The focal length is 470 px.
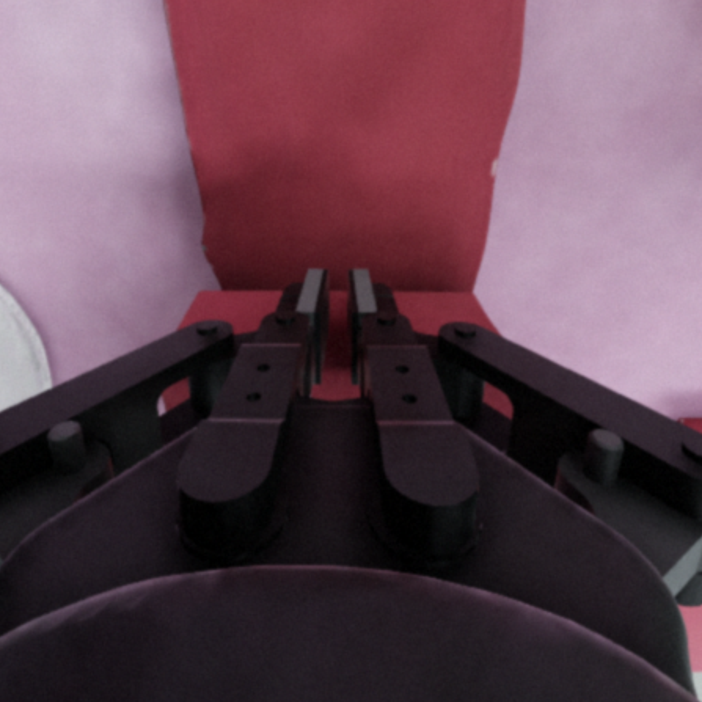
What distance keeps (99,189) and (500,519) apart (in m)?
0.242

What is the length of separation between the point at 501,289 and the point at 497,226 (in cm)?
4.1

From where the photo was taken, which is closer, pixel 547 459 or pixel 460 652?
pixel 460 652

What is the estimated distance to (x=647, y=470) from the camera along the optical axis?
8.1cm

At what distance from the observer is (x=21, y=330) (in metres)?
0.281

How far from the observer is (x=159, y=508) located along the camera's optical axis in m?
0.070

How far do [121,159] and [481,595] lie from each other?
0.247 m

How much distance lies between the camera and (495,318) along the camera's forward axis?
28.5cm

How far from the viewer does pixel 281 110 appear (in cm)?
15.2

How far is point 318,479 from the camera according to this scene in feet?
0.245

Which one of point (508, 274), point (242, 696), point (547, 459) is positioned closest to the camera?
point (242, 696)

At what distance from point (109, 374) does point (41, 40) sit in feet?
0.614

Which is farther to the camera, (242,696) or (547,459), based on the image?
(547,459)

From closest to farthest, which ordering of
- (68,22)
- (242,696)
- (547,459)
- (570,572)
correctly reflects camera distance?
1. (242,696)
2. (570,572)
3. (547,459)
4. (68,22)

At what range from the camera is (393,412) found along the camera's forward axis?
79 millimetres

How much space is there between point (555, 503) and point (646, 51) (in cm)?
21.7

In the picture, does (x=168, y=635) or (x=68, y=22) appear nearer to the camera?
(x=168, y=635)

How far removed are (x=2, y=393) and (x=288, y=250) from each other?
235mm

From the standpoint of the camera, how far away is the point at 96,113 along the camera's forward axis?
20.1 cm

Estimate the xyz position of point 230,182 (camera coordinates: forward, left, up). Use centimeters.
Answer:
(17.0, 4.7, 6.7)

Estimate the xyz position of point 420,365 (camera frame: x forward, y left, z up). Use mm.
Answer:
(91, -13, -1)

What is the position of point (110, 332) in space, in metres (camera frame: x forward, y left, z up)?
(0.289, 0.150, 0.017)

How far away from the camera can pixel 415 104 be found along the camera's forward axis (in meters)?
0.152
